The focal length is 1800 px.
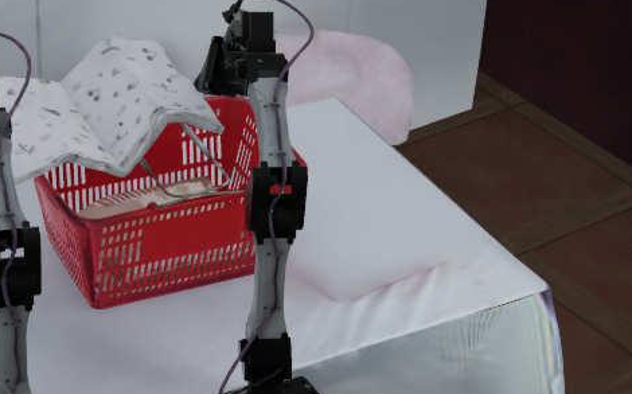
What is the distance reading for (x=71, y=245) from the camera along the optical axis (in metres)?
3.298

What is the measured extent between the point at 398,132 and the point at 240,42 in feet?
5.491

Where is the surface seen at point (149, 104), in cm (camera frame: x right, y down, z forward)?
(-29.0, -16.2, 315.1)

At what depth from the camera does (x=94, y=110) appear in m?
3.236

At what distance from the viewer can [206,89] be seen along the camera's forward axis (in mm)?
3186

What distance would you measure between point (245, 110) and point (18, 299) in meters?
0.923

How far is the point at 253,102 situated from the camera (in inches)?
118.62

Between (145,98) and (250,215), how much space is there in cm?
36.1

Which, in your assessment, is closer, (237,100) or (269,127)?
(269,127)

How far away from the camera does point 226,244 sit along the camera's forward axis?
133.64 inches

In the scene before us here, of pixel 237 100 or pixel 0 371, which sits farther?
pixel 237 100

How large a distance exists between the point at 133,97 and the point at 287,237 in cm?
42.6

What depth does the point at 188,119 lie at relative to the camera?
3.141m

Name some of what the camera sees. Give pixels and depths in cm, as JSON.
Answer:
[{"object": "white printed cloth", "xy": [137, 93], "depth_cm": 318.6}, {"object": "red plastic basket", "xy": [214, 237], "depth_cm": 336.6}]

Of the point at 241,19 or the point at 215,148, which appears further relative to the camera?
the point at 215,148

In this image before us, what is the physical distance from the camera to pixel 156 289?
339.2cm

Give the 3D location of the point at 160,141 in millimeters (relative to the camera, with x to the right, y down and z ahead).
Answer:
(-307, -109, 3557)

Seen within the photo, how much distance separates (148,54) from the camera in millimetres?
3320
